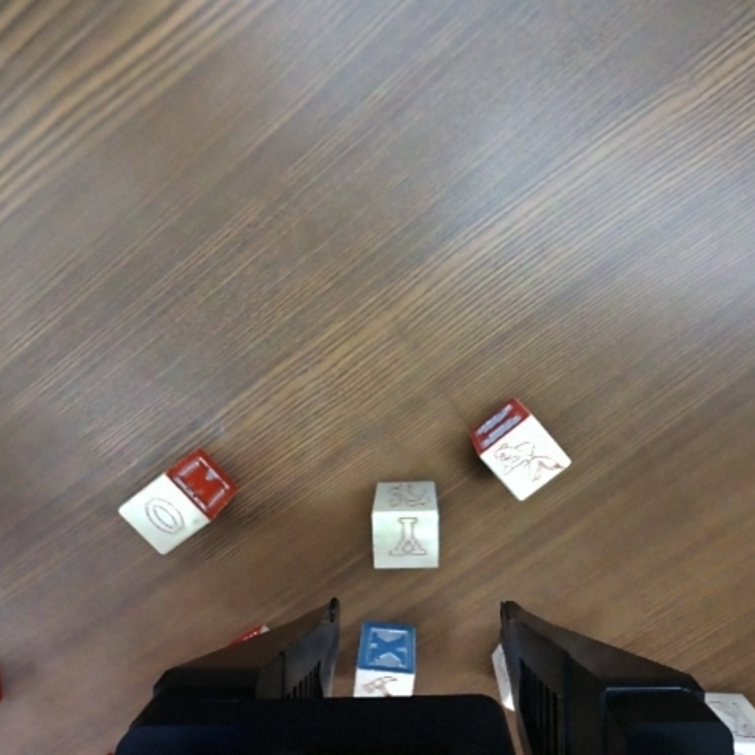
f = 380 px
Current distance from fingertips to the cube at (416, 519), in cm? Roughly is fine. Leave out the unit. 4
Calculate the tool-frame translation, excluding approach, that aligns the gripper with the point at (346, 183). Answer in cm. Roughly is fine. left: 3 / up: 18
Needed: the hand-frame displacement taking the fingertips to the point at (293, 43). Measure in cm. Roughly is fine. left: 5 / up: 24 / forward: 1
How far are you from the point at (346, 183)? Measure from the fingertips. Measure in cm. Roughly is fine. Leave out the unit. 19
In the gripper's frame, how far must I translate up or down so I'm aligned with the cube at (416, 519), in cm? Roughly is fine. up: 3
